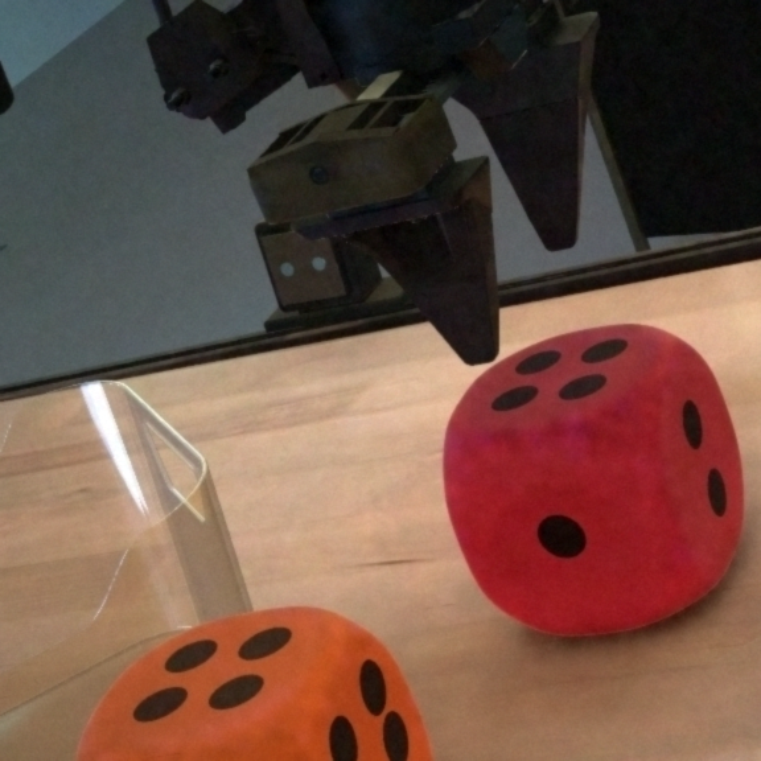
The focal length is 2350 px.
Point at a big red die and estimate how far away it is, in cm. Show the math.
Position in the image: (579, 457)
Opposite edges: (557, 335), (630, 628)
Size in pixels = √((630 − 557)² + (628 − 335)²) = 302 px
Actual size ≈ 10.7 cm
Depth = focal length × actual size / size in pixels = 2350 × 10.7 / 302 = 83.3 cm
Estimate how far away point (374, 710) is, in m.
0.689
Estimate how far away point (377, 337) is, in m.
1.126
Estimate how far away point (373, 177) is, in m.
0.671
